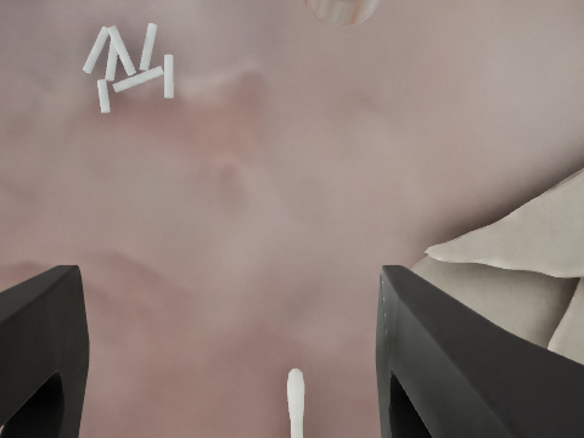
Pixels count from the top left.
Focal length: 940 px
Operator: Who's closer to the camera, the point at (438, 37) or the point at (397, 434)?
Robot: The point at (397, 434)
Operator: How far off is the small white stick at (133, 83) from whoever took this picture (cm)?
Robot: 23.3 centimeters
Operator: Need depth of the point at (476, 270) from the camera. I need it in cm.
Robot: 23.3 centimeters
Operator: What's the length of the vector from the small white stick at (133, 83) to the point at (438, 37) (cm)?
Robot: 7.8 centimeters
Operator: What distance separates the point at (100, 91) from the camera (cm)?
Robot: 23.3 centimeters
